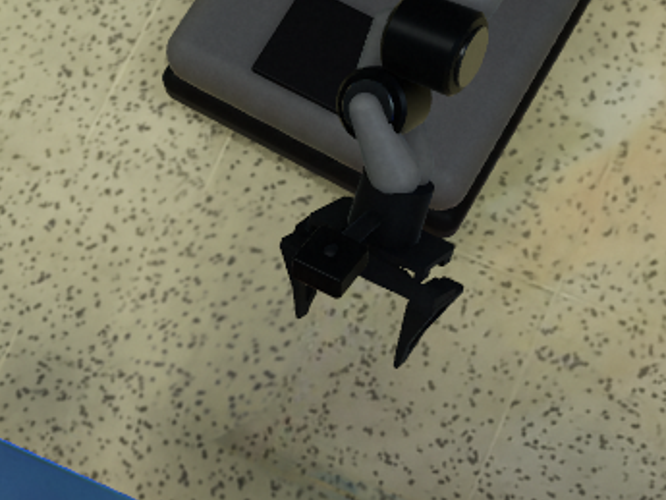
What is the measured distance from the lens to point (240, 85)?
179.7 cm

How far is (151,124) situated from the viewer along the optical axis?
78.30 inches

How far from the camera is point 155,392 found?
1.859m

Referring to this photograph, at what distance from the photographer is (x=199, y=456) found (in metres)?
1.830

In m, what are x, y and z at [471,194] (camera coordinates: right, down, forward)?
(0.193, -0.078, 1.835)

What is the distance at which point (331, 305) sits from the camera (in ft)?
6.221

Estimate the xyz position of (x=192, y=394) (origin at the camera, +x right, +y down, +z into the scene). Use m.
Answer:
(-0.203, 0.209, 1.857)

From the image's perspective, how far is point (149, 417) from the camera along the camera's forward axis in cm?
184.8

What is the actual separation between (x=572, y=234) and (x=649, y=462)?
0.343 metres

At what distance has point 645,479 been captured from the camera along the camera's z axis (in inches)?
71.43

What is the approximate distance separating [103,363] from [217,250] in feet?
0.781

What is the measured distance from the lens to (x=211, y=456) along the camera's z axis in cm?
183.0

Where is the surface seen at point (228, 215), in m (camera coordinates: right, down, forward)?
(-0.157, -0.052, 1.941)

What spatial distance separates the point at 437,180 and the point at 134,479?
597mm

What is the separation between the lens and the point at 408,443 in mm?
1833
